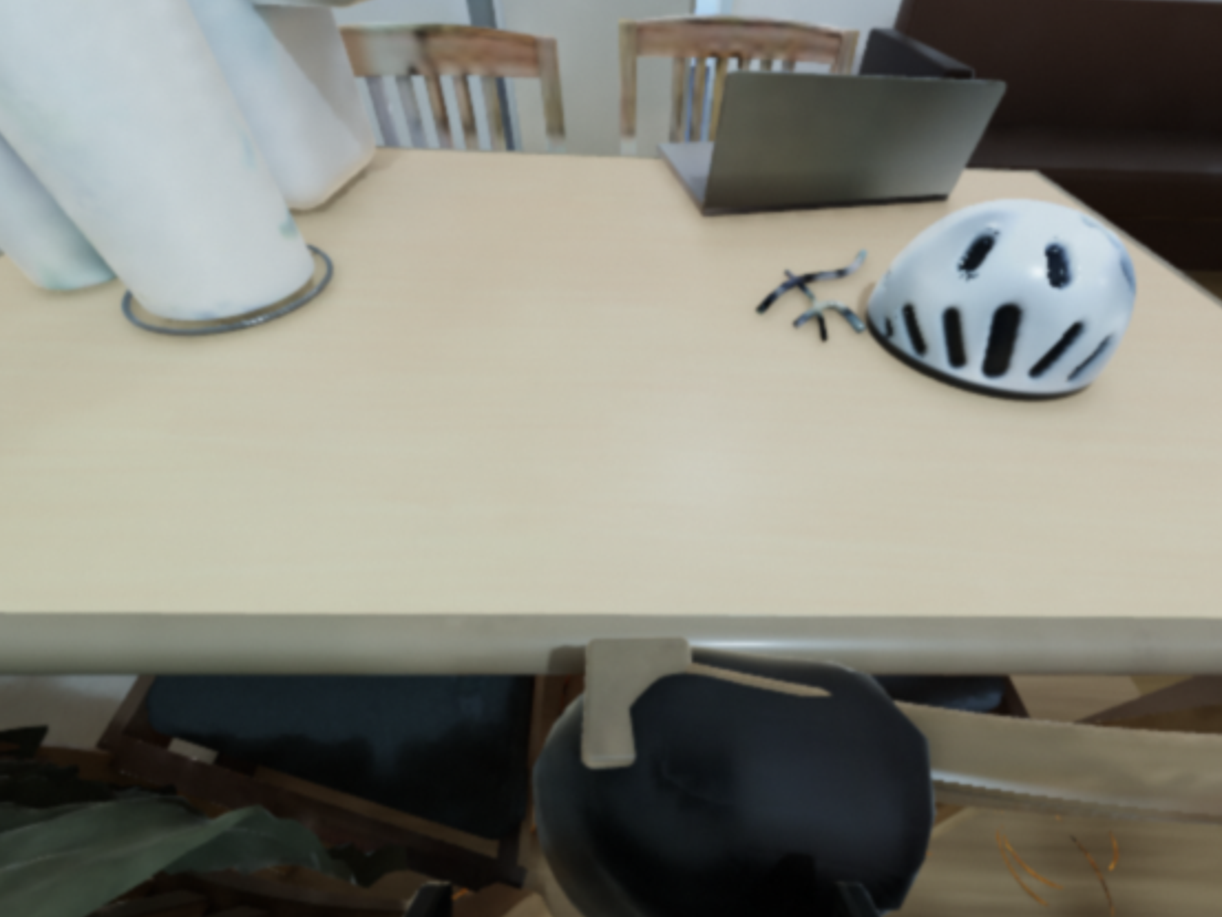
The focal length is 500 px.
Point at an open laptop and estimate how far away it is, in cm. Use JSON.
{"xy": [785, 124], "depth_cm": 54.8}
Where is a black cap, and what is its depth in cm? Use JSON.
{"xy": [834, 794], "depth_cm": 12.7}
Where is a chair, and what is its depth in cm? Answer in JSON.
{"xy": [664, 36], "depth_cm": 97.5}
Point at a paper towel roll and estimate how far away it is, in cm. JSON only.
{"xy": [98, 71], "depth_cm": 30.4}
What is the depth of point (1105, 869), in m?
0.821
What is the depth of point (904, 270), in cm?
41.5
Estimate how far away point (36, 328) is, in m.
0.413
